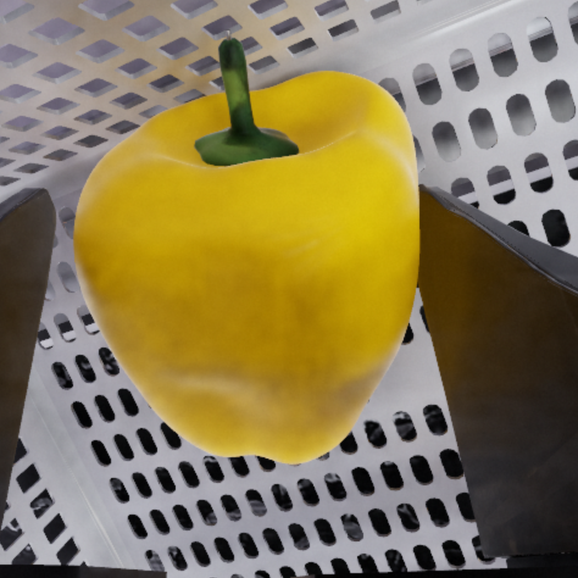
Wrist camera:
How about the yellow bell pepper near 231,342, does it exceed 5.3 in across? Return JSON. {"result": false}
